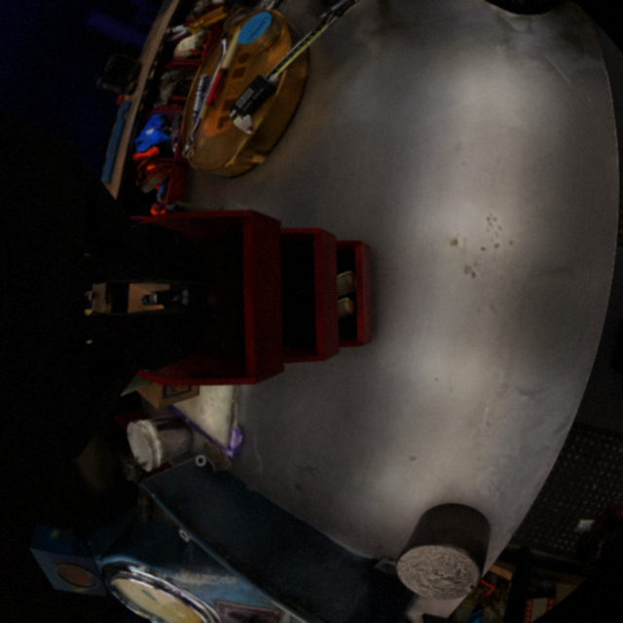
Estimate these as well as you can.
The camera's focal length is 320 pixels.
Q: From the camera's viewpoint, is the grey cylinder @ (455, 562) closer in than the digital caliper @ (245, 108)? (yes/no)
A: Yes
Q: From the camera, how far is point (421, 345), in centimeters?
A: 30.7
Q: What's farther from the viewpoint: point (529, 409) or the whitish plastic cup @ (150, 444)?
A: whitish plastic cup @ (150, 444)
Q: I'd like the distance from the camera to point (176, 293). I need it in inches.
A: 6.9
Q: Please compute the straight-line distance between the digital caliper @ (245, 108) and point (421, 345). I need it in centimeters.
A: 34.9
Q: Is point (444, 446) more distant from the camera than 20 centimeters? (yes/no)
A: Yes
